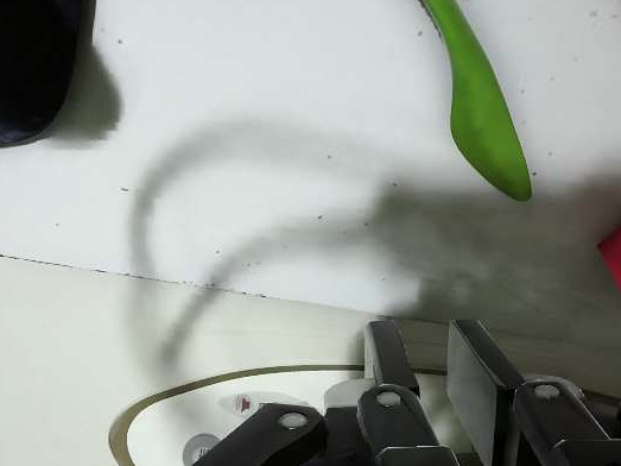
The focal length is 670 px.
Q: Say which is more distant from the camera: the surface at (349, 41) or the surface at (185, 190).
A: surface at (185, 190)
Q: From the green utensil at (489, 138), how far is the surface at (185, 190)? (in millimeters) Number only.
A: 133
Q: The surface at (357, 181) is how far from the camera? (in millimeters) Number only.
A: 300
Q: What depth would a depth sensor at the camera report for the green utensil at (489, 138)? (in millimeters) Number only.
A: 281
Q: Please estimate how far the surface at (490, 346) lies from the surface at (349, 41). (in millimeters) Number only.
A: 149
